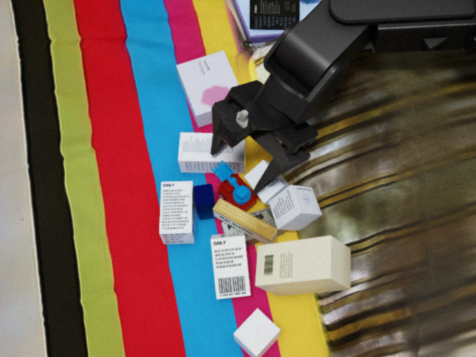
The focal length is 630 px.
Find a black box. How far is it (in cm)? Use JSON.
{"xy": [274, 15], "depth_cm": 103.8}
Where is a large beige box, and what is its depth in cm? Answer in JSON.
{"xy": [299, 275], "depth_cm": 69.8}
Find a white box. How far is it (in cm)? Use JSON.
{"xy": [230, 245], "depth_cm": 72.6}
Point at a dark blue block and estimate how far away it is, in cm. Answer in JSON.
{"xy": [201, 204], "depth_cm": 76.0}
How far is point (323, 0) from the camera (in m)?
0.67
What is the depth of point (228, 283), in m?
0.73
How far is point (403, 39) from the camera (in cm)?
67.9
